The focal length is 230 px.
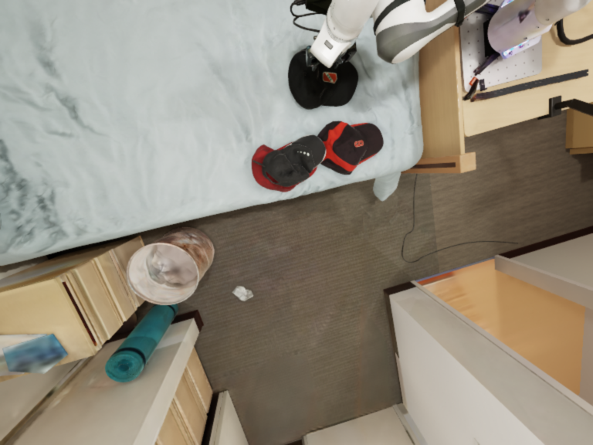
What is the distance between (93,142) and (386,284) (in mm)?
2112

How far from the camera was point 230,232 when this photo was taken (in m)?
1.749

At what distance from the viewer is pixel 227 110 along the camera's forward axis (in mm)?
858

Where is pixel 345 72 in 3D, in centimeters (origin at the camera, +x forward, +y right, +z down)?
(86.6, 18.4, -56.3)

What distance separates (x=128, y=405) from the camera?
1.117 m

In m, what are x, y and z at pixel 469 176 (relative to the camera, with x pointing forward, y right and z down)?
(1.937, 1.453, -0.385)

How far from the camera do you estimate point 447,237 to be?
202.6 cm

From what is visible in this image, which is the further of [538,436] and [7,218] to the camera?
[538,436]

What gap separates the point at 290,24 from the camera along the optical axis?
0.846 m

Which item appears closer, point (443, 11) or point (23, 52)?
point (443, 11)

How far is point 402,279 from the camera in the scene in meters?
2.048

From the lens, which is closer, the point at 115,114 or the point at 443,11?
the point at 443,11

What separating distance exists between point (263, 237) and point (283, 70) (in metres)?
1.170

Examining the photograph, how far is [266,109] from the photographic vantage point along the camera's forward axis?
0.878 meters

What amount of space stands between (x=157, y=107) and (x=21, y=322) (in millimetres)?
1094

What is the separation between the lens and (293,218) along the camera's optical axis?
1.795m

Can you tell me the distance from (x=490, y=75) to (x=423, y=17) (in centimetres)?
75.8
